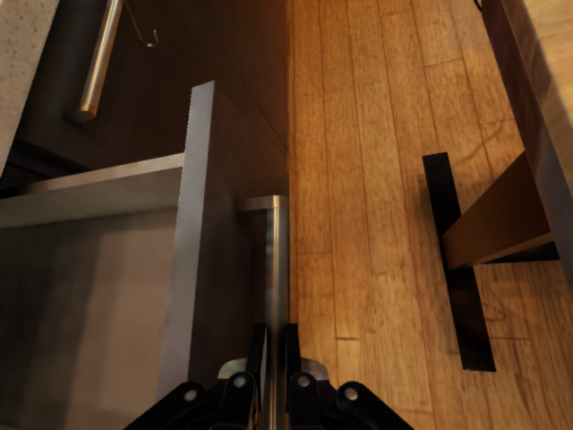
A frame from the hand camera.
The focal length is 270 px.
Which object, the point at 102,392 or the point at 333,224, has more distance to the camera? The point at 333,224 sits farther back.
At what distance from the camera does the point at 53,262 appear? Depth: 0.351 metres.
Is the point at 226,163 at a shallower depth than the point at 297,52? Yes.
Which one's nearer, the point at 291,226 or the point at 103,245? The point at 103,245 is closest.
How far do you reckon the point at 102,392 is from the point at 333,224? I'd say 0.846 metres.
